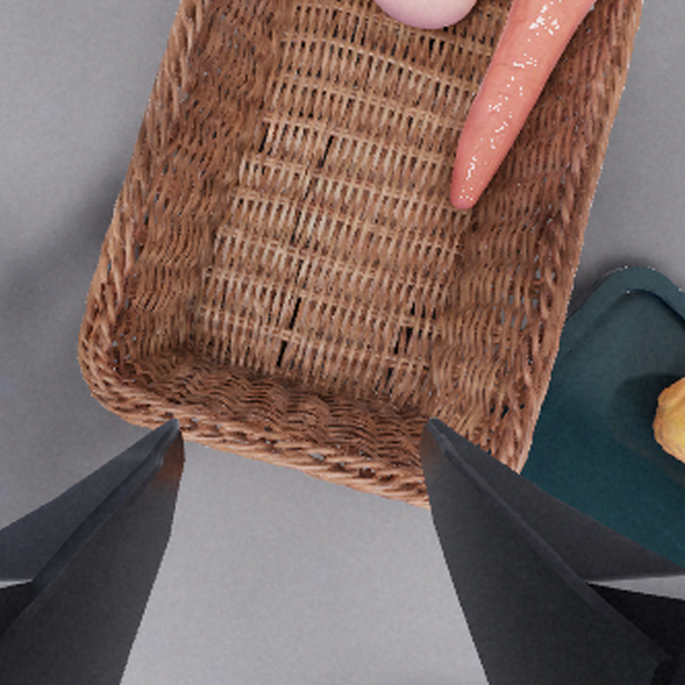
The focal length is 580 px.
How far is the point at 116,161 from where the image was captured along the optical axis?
1.008 ft

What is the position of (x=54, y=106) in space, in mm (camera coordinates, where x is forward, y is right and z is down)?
(307, -159, -129)

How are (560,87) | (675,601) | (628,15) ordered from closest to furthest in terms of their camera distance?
(675,601) → (628,15) → (560,87)

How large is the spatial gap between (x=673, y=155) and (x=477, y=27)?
0.125 m

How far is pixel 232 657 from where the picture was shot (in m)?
0.294

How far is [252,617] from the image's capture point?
296mm

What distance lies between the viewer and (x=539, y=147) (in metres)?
0.282

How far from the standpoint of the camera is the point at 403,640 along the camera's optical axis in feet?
0.982

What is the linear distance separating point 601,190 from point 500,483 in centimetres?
27.0

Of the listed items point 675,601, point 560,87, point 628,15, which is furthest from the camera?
point 560,87

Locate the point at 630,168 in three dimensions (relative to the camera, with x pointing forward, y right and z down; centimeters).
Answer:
(32.2, 15.2, -9.3)

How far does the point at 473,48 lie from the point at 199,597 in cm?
32.0

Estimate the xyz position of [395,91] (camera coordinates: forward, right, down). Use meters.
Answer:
(0.318, 0.027, -0.136)

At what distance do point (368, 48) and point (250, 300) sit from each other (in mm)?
144

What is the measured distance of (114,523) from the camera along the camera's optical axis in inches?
3.37

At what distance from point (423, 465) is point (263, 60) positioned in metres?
0.253

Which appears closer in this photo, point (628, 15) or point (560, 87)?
point (628, 15)

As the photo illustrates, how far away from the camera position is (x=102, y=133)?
308mm

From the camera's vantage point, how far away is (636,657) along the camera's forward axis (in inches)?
2.49

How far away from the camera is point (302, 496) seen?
0.988 feet

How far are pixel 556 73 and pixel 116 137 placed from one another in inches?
8.91
